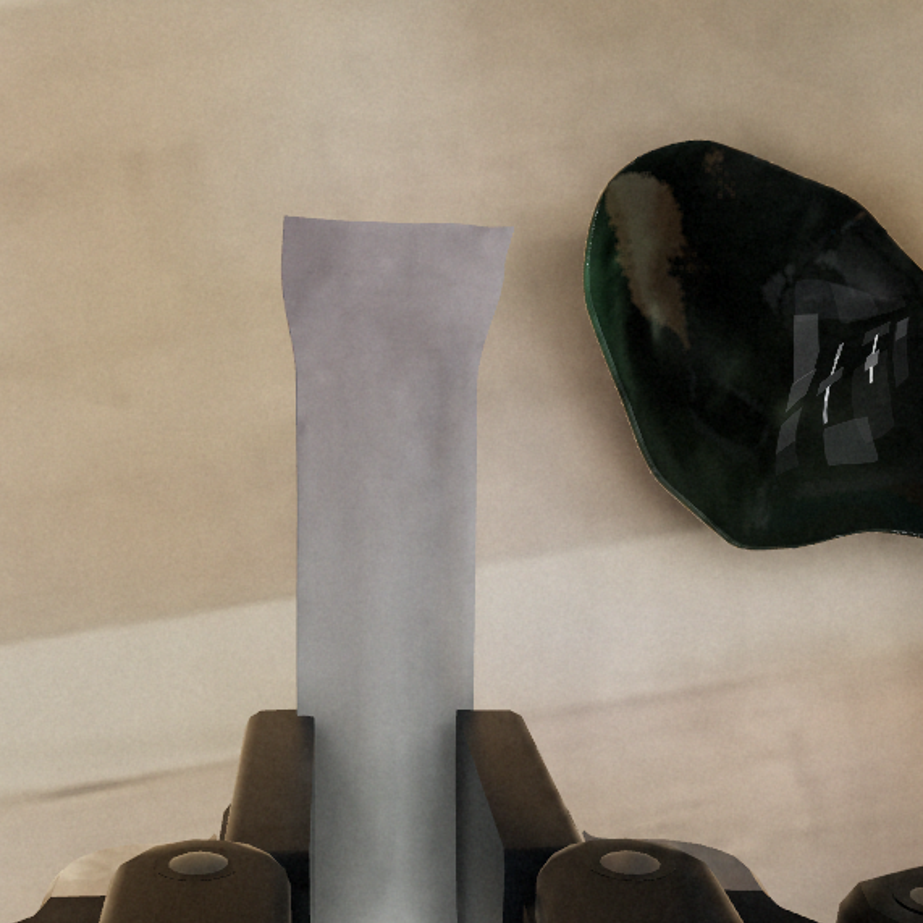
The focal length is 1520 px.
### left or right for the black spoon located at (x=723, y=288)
Right.

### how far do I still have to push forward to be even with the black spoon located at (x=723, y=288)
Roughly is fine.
Approximately 11 centimeters.

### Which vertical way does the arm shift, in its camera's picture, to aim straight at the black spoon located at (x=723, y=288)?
Up.

